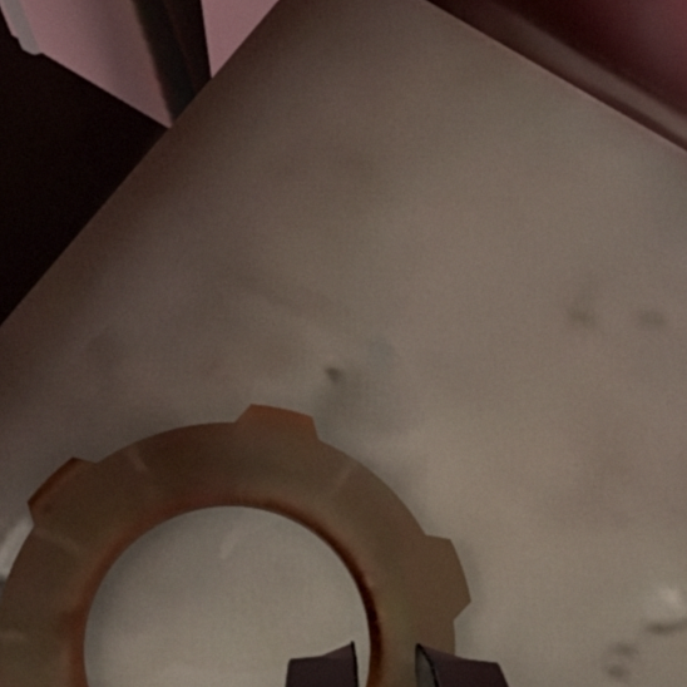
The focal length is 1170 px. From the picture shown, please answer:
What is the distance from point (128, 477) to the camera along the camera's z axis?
9.41 inches

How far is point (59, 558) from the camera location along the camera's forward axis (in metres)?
0.23

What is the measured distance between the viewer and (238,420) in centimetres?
24.4

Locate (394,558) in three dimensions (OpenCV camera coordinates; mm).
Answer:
(10, 44, 235)

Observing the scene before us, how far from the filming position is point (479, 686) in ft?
0.59

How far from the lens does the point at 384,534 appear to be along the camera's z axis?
0.24m

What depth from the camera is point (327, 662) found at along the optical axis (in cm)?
19.1

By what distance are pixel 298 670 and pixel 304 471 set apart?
0.195 ft

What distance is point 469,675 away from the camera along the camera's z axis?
18.6 cm

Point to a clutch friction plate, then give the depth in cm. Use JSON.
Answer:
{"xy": [39, 668], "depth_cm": 22.6}

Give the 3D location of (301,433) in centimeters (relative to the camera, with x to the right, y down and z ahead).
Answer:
(-0.9, 1.9, 24.3)

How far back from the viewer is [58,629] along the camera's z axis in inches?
9.00
